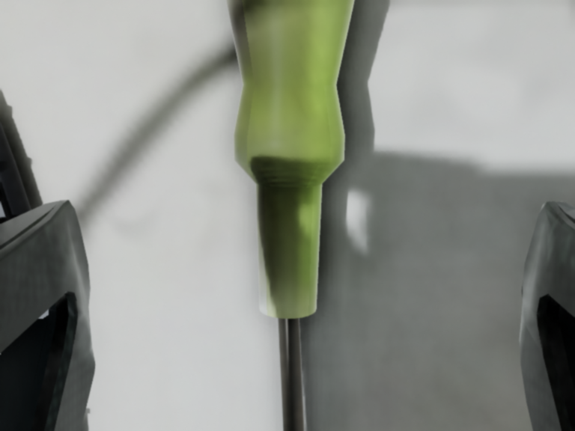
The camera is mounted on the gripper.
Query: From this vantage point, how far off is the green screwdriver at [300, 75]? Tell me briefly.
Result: The green screwdriver at [300, 75] sits 12.5 cm from the camera.
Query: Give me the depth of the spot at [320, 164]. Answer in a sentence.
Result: Relative to the camera, the spot at [320, 164] sits at a depth of 12.8 cm.
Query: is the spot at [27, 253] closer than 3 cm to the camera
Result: no
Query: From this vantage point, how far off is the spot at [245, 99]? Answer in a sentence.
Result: The distance between the lens and the spot at [245, 99] is 13.0 cm.
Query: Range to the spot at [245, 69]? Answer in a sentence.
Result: By my estimate, the spot at [245, 69] is 12.9 cm from the camera.
